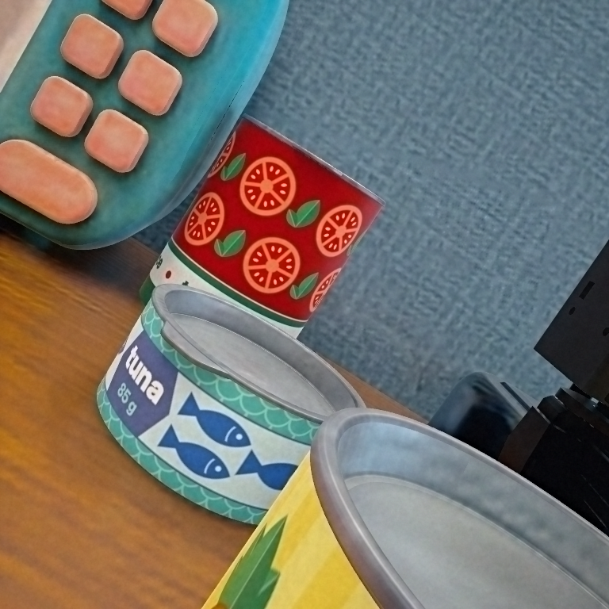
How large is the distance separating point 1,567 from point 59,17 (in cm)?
18.2

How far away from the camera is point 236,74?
0.755 feet

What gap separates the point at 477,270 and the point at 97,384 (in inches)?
9.39

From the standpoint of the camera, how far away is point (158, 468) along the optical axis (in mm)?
155

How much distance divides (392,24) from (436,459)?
29.2cm

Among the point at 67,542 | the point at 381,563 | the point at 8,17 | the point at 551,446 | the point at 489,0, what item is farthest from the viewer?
the point at 489,0

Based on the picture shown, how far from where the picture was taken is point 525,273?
36.5 cm

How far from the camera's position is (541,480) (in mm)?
170

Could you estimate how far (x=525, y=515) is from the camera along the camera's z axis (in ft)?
0.328

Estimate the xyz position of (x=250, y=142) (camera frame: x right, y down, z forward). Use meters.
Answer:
(-0.020, -0.059, 0.248)

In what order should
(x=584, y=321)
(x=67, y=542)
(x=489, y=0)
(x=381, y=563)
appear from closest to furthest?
(x=381, y=563)
(x=67, y=542)
(x=584, y=321)
(x=489, y=0)

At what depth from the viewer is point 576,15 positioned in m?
0.339

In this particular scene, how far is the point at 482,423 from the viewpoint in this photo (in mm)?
279

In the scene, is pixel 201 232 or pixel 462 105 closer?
pixel 201 232

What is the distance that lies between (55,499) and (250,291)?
130 mm

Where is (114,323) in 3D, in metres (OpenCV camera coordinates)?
(-0.064, 0.006, 0.229)

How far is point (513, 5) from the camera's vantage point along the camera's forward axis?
1.107 feet

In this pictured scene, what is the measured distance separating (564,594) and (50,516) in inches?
3.46

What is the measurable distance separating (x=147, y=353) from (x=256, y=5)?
12.9 cm

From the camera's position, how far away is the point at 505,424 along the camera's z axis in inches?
10.49

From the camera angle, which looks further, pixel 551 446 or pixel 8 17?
pixel 8 17

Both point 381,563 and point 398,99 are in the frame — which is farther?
point 398,99

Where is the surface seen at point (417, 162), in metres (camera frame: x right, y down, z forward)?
(0.059, -0.074, 0.353)
